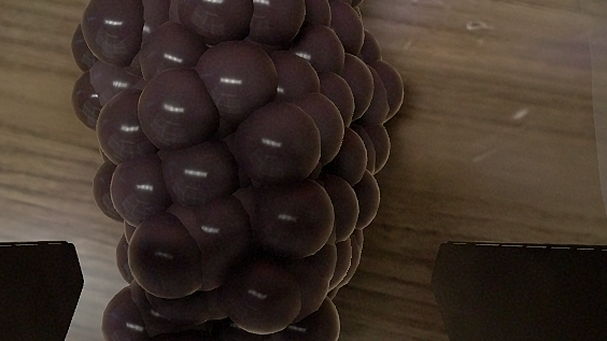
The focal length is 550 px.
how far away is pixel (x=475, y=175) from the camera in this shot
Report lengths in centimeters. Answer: Roughly 17.8 cm.
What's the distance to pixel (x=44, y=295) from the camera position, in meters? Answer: 0.092 m from the camera.
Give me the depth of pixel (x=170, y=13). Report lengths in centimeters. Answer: 13.0 cm.
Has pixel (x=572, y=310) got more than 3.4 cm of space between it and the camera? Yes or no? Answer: yes
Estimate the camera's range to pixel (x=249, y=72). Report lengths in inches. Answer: That's 4.7 in.
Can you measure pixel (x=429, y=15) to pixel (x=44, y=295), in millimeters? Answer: roughly 145 mm
